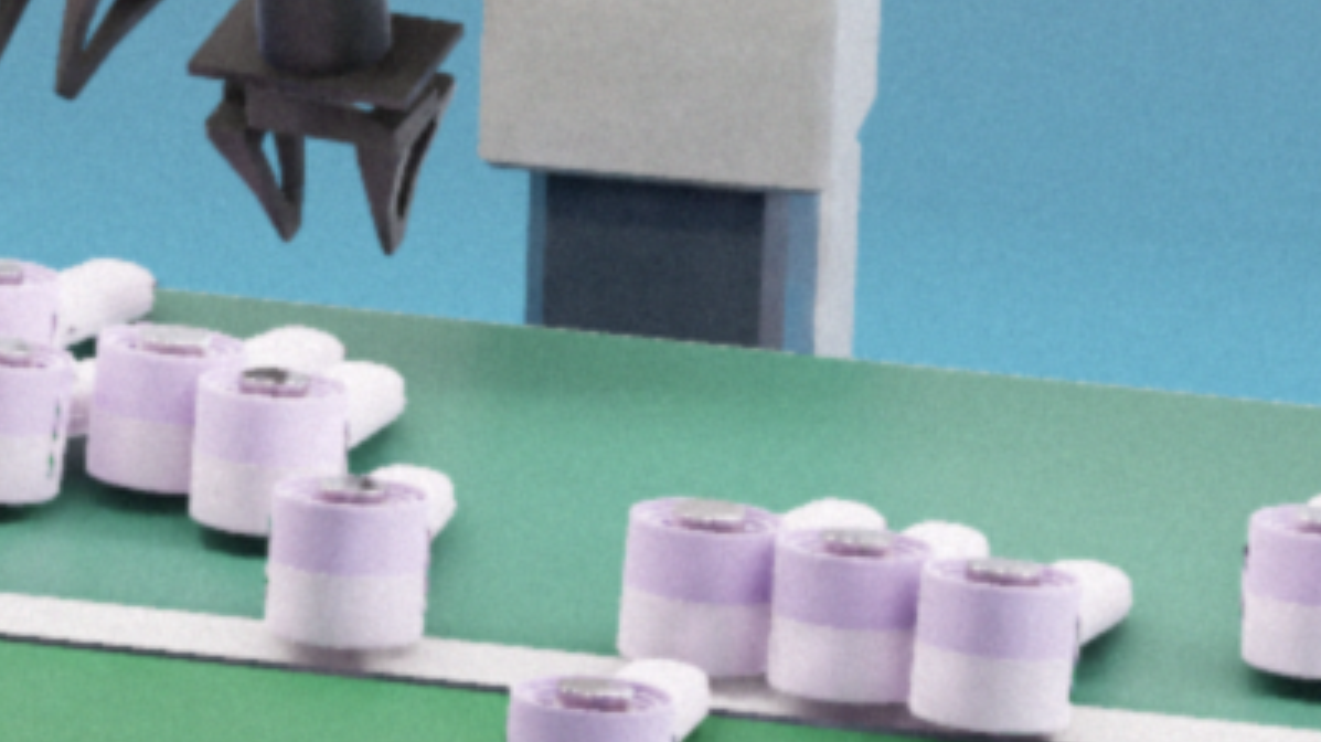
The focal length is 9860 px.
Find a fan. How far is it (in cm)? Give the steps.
Pixel: (968, 647)
Endpoints: (1017, 735), (1024, 560)
Size in the image = sqrt((1024 - 1017)**2 + (735 - 560)**2) = 175 px
Real size ~ 7.0 cm
Distance = focal length * real size / size in the image = 9860 * 7.0 / 175 = 394.4 cm
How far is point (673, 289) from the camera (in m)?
4.582
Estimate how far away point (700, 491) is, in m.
4.163
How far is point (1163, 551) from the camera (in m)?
4.106
